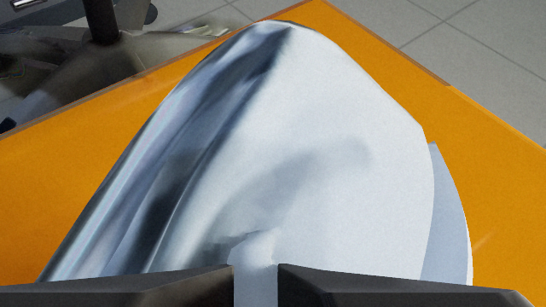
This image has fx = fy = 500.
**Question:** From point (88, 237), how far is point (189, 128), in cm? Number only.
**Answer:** 3.9

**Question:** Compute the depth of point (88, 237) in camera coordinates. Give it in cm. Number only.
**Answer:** 13.1

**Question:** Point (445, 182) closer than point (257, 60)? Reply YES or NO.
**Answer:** NO.

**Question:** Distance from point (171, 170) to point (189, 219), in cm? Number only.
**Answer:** 2.0

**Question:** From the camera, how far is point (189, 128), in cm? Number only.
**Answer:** 13.2

